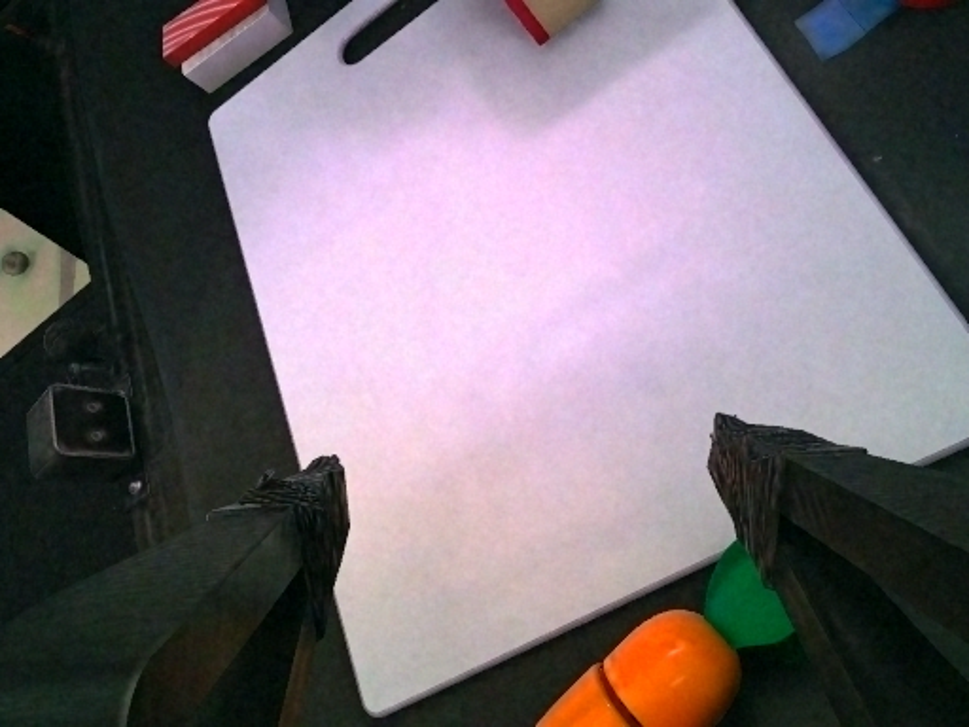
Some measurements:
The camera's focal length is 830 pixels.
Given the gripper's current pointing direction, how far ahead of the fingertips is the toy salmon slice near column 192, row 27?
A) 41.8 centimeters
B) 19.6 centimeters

A

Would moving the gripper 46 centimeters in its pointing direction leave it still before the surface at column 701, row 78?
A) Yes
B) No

B

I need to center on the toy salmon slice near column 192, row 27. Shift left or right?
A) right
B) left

B

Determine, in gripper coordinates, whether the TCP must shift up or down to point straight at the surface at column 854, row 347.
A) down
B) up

A

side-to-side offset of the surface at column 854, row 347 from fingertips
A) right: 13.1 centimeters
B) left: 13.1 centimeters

A

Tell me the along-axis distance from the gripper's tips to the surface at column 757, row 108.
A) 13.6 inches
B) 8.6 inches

B

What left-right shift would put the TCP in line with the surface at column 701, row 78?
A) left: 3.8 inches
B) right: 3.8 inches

B

